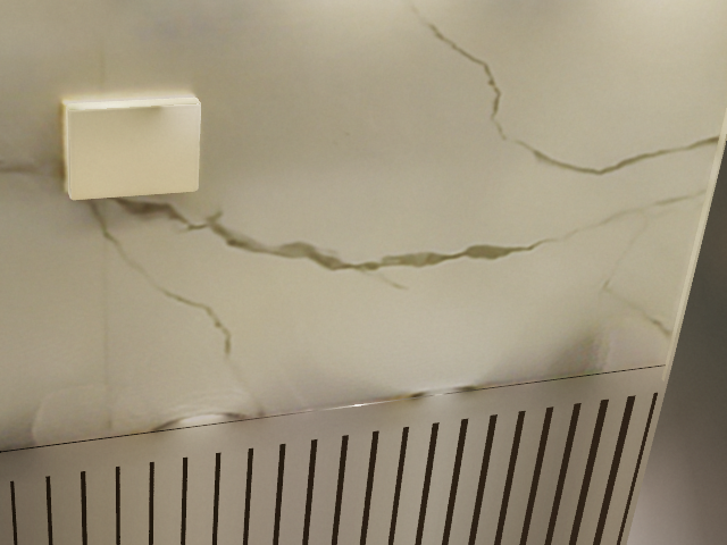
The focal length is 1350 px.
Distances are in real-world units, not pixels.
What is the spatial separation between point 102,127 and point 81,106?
2.7 centimetres

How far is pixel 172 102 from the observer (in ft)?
3.999

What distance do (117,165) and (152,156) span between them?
0.033 meters

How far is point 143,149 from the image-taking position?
1.230 m

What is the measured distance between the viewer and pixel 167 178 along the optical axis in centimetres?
125.4

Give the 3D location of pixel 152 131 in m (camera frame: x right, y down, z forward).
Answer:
(-0.191, -0.128, 1.223)

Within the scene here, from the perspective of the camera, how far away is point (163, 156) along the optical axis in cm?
124.0

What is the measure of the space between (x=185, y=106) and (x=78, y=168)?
11.2 cm

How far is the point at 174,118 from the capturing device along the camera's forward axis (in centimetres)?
122.4

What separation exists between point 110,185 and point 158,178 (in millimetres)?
44

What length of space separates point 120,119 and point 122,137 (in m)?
0.018

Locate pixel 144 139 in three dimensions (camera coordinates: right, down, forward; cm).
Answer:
(-19.9, -12.1, 122.5)

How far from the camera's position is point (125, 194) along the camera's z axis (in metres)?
1.249

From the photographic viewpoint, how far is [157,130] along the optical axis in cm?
122.4

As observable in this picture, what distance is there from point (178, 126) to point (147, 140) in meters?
0.031

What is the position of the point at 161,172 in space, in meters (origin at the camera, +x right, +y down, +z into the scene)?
(-0.187, -0.093, 1.248)

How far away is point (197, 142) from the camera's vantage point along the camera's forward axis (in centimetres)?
124.4

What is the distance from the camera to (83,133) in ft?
3.946
